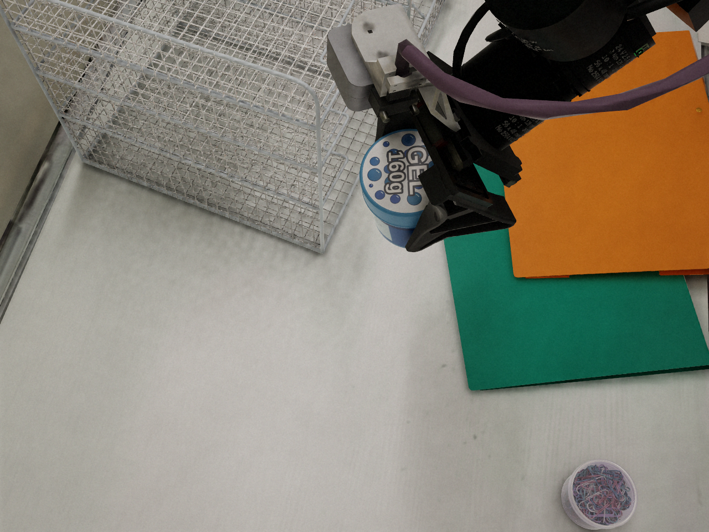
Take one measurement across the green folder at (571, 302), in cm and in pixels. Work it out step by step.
Actual size: about 23.5 cm
Edge pixels: (455, 313), (689, 291)
Apparent size = sqrt((689 - 455)^2 + (313 - 291)^2) = 235 px
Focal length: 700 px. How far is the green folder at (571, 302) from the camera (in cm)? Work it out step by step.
Distance from the camera = focal length * actual size / apparent size = 700 * 23.5 / 235 = 70.0 cm
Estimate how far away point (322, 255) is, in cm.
74.7
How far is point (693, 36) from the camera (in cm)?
87.6
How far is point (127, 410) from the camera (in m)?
0.675
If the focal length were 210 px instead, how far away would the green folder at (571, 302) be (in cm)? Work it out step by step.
Distance from the camera = focal length * actual size / apparent size = 210 * 23.5 / 235 = 21.0 cm
